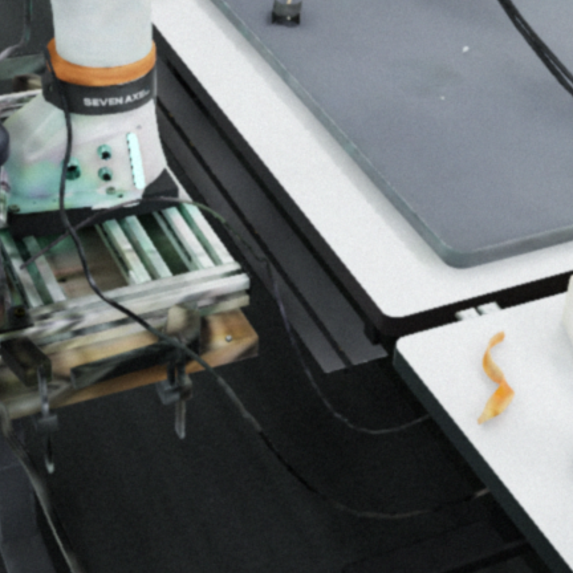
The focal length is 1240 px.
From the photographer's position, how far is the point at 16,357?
127.4cm

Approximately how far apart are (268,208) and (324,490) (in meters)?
0.633

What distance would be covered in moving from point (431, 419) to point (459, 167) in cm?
75.0

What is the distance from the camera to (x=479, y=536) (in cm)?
196.2

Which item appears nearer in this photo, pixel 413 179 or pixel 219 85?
pixel 413 179

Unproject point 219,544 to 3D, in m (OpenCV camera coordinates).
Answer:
(-0.107, 0.413, 1.974)

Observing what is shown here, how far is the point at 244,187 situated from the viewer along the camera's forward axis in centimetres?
166.9

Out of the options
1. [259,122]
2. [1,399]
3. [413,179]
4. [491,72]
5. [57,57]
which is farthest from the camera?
[491,72]

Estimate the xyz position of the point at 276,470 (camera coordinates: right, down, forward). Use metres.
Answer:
(-0.017, 0.313, 2.106)

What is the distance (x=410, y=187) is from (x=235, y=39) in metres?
0.454

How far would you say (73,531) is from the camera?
6.516ft

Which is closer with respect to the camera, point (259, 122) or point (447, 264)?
point (447, 264)

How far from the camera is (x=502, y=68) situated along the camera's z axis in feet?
5.844

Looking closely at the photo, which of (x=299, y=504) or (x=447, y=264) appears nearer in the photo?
(x=447, y=264)

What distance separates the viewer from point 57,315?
1.338m

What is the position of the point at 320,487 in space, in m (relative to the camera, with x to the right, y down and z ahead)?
(0.057, 0.338, 2.077)

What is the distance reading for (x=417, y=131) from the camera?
5.362 feet

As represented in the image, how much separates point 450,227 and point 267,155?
267 mm

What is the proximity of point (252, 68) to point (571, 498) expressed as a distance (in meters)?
0.859

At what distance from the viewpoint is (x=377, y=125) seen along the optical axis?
5.396ft

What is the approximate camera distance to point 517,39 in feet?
6.087

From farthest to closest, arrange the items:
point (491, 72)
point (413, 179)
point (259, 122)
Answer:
point (491, 72) > point (259, 122) > point (413, 179)

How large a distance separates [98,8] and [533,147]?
0.604m
